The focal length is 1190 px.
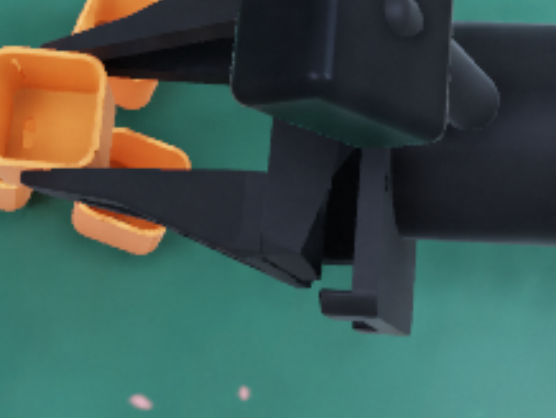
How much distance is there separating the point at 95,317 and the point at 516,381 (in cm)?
15.7

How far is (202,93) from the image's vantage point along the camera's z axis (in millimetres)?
452

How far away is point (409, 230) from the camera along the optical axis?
297 mm

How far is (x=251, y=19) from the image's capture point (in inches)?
8.34

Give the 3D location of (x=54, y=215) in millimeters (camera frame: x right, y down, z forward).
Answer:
(-78, 2, 431)

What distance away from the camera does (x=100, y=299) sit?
1.405 ft

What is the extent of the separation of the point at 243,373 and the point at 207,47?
14.0 cm

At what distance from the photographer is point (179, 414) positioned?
425 millimetres

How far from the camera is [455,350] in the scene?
450 mm

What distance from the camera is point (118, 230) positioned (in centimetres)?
40.5

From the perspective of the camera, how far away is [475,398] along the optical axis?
1.467ft

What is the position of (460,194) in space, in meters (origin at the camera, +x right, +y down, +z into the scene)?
(0.043, -0.003, 0.282)

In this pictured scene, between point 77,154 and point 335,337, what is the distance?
0.14m

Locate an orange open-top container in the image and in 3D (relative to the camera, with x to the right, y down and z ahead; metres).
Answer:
[26, 75], at (-0.070, -0.038, 0.342)

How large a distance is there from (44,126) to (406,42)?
162mm
